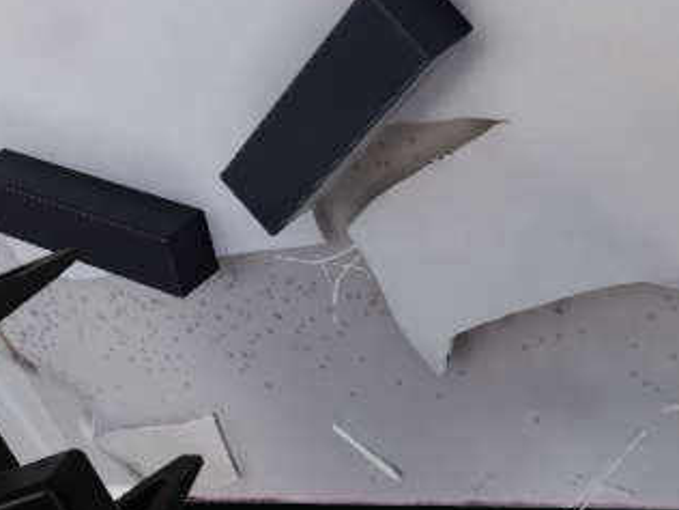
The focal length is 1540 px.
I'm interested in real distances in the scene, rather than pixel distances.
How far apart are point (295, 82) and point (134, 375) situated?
1.037 ft

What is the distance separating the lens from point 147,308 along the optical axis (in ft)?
2.625

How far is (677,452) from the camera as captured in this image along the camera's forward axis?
0.597 metres

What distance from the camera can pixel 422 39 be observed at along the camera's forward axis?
52.5 centimetres

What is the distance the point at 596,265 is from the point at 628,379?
0.057m

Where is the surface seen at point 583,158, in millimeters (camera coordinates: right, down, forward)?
(86, -34, 538)

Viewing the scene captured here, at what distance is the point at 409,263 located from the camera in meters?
0.630

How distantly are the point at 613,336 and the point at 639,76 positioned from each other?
12.3 cm

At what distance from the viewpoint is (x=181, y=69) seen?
0.661 meters

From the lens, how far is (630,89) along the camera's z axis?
507mm

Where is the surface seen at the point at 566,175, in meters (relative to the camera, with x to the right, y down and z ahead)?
(0.081, -0.028, 0.548)

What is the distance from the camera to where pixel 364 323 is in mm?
685

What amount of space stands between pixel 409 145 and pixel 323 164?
0.119 feet

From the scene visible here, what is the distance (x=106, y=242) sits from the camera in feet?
2.386

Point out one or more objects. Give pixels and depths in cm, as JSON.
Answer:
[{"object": "black bar", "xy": [394, 7], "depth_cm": 52.6}, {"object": "small white scrap", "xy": [149, 450], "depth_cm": 87.6}]
